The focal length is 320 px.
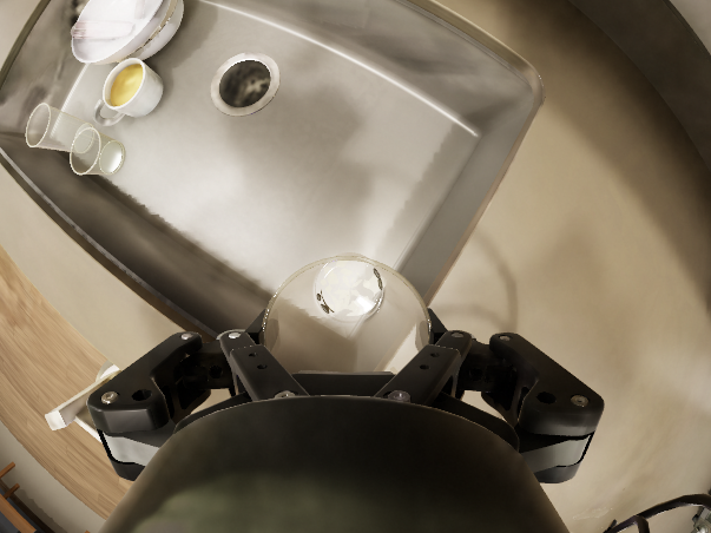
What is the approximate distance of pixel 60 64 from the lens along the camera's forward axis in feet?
1.091

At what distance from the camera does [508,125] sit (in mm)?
330

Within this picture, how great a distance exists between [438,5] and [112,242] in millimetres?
431

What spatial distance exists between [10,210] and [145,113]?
0.873 feet

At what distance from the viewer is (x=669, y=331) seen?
0.283m

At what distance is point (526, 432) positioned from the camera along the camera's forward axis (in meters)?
0.069

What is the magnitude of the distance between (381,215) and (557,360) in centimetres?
29.3

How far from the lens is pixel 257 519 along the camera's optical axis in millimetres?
19

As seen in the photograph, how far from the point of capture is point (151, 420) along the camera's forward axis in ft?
0.212

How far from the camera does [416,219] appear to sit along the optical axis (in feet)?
1.473

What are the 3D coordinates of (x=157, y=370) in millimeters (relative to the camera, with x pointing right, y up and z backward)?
(-62, -32, -84)

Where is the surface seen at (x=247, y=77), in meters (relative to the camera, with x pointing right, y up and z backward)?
(-0.164, 0.289, -0.415)

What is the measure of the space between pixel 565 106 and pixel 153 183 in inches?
22.04

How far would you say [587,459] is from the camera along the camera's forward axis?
0.302 metres

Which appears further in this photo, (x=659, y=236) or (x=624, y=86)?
(x=659, y=236)

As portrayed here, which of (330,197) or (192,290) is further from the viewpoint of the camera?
(330,197)

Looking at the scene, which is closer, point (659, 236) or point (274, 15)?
point (659, 236)
